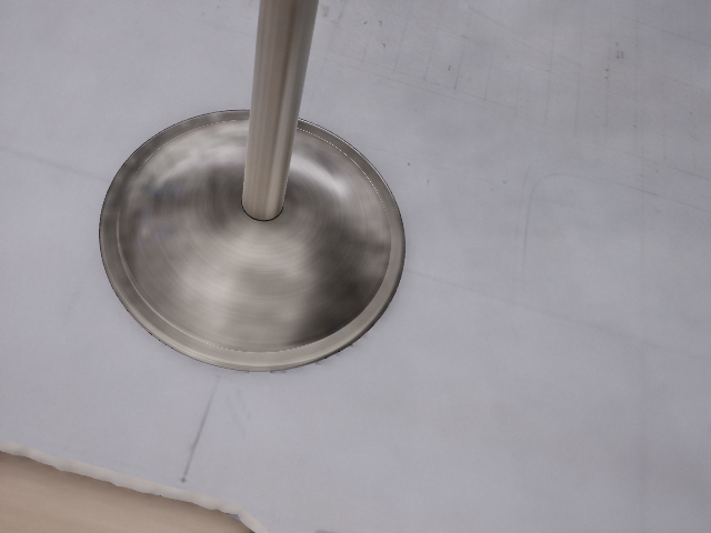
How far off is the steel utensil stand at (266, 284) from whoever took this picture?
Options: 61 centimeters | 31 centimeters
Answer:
31 centimeters
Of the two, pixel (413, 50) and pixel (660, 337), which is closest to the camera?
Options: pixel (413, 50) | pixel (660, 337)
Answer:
pixel (660, 337)
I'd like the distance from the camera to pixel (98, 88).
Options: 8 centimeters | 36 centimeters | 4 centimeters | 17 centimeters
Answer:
36 centimeters
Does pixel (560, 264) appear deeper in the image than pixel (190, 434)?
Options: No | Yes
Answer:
Yes
